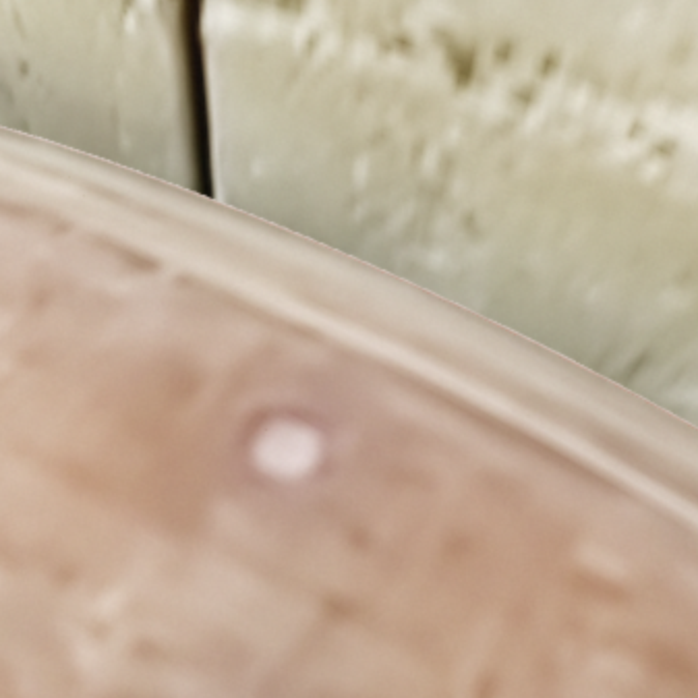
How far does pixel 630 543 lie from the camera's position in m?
0.12

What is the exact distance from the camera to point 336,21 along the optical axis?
213mm

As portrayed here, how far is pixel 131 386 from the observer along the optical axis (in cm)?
13.5

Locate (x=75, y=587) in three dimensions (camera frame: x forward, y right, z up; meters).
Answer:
(0.111, -0.044, -0.038)

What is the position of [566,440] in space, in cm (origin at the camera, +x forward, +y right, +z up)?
(13.7, 4.1, -1.6)

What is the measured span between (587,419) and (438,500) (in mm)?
36

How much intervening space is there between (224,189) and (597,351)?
15.5 cm

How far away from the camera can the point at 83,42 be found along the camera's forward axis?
0.876 ft

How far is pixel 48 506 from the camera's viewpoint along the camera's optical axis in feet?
0.39

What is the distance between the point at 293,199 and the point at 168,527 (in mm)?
177

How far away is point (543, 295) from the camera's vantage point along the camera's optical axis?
0.817 feet

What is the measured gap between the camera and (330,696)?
10.4 centimetres

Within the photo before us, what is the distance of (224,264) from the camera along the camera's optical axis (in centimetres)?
15.6

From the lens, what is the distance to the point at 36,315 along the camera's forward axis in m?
0.14

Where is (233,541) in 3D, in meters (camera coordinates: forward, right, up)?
(0.119, -0.019, -0.031)

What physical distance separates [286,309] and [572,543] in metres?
0.07
